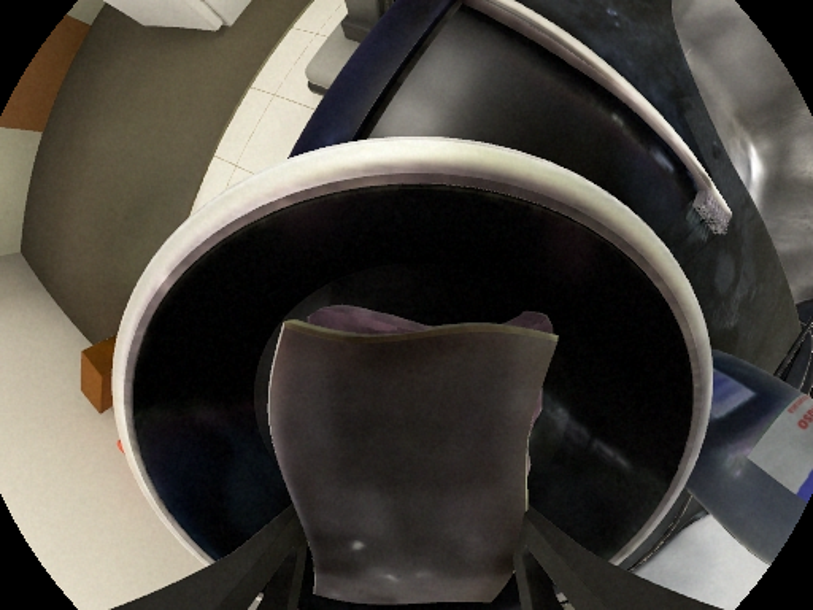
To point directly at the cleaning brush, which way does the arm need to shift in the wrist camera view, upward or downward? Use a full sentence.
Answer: To face the cleaning brush head-on, the arm should shift in its camera frame up.
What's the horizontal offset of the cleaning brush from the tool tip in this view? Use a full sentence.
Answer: Lining my fingers up with the cleaning brush takes a sideways move of 42 mm to the right.
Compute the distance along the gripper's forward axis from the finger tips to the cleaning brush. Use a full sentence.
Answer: Along where the gripper points, the separation between its tips and the cleaning brush is 38 mm.
